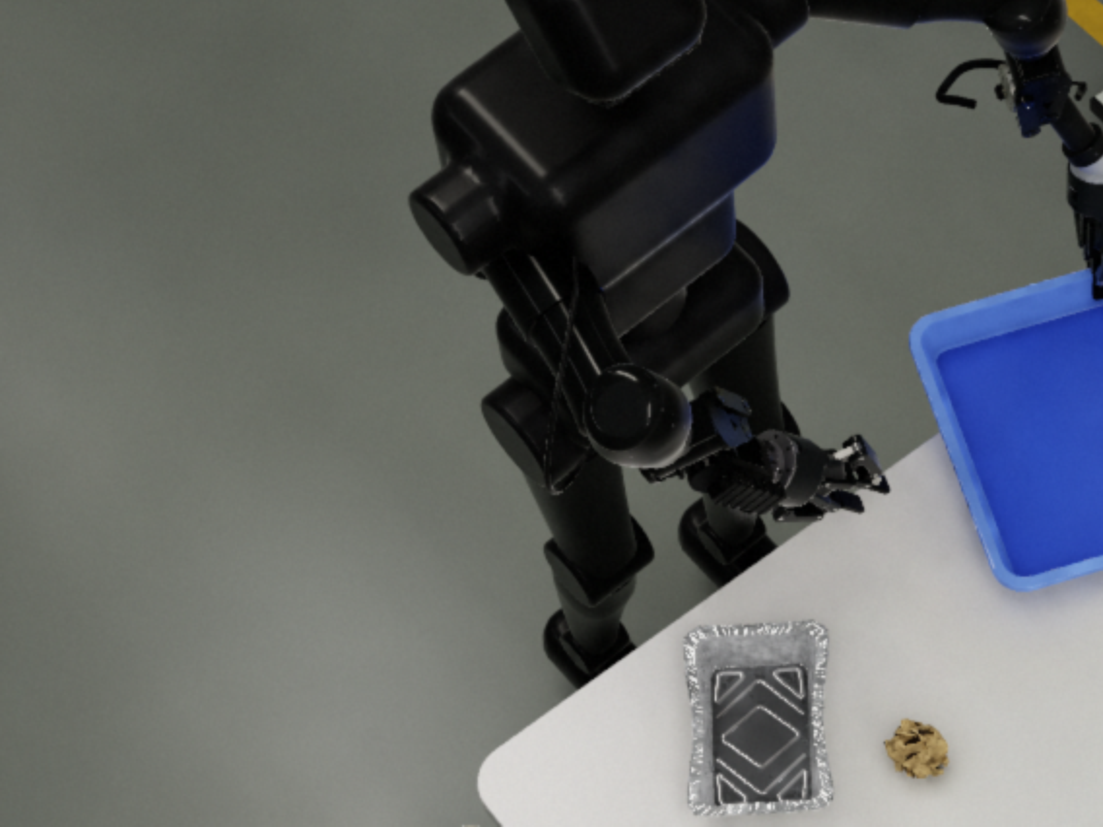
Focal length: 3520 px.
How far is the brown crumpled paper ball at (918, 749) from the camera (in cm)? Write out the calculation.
Actual span ≈ 6.9 cm
Edge pixels: (886, 739), (949, 760)
Span in the image = √((949 − 886)² + (760 − 739)²) = 66 px
Distance from the camera = focal length × actual span ÷ span in the image = 3520 × 6.9 ÷ 66 = 368.0 cm
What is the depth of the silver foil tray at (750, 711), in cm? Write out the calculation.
Actual span ≈ 14.0 cm
Edge pixels: (691, 721), (823, 716)
Span in the image = √((823 − 691)² + (721 − 716)²) = 132 px
Distance from the camera = focal length × actual span ÷ span in the image = 3520 × 14.0 ÷ 132 = 373.3 cm
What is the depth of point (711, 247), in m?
3.656
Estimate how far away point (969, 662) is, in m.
3.796
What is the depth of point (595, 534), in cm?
403.1
